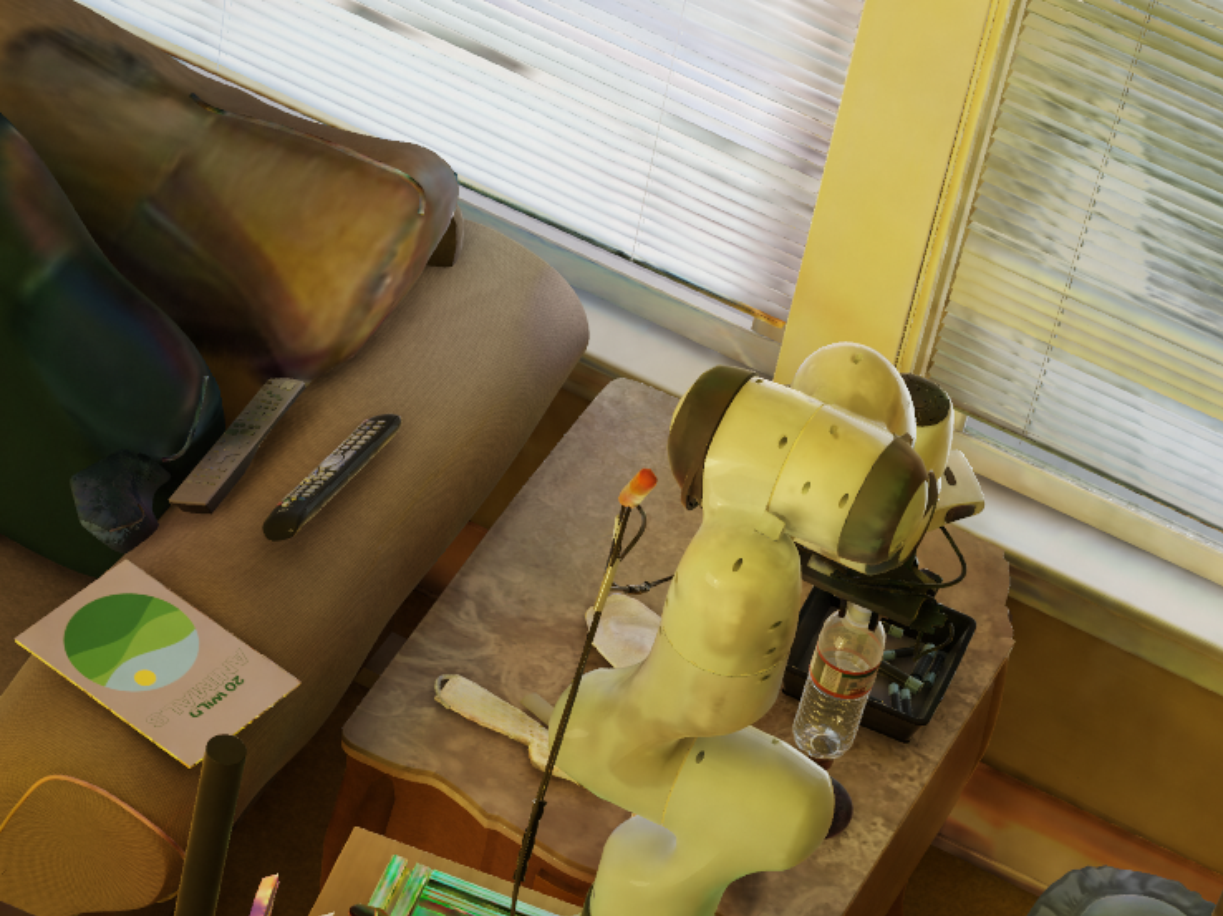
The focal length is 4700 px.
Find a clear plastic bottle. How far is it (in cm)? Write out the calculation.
Position in the image: (837, 674)
Edges: (807, 676), (868, 695)
Span in pixels = √((868 - 807)² + (695 - 676)²) = 64 px
Actual span ≈ 6.2 cm
Depth = focal length × actual span / span in pixels = 4700 × 6.2 / 64 = 455.3 cm
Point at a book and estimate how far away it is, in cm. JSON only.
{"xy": [159, 666], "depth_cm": 448.9}
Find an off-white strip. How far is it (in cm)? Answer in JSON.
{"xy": [511, 723], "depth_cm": 471.2}
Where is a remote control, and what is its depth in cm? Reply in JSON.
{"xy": [209, 491], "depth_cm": 466.6}
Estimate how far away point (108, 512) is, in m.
4.648
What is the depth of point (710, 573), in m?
3.779
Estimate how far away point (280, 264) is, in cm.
478.9
